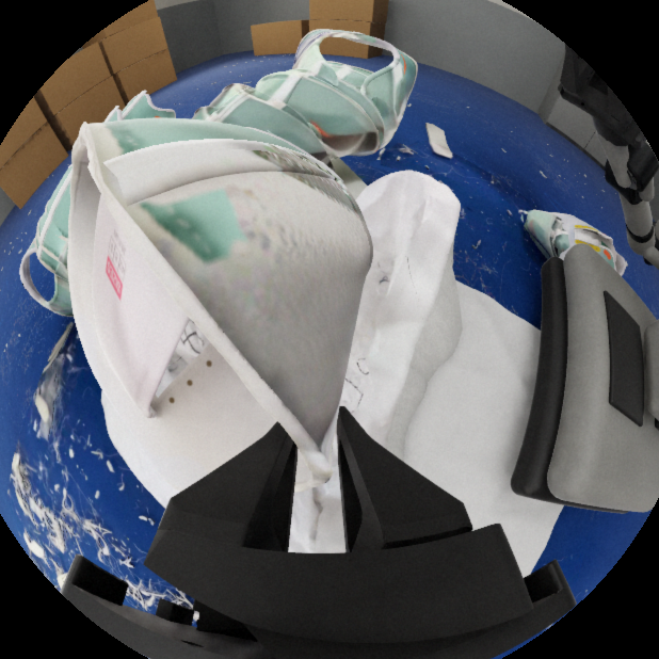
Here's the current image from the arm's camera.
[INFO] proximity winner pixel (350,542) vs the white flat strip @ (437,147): pixel (350,542)
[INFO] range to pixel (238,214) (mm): 53
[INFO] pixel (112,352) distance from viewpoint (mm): 99
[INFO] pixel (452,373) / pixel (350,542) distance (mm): 396
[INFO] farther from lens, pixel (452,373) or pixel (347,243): pixel (452,373)
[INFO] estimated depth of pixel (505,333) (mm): 441
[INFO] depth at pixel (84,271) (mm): 125
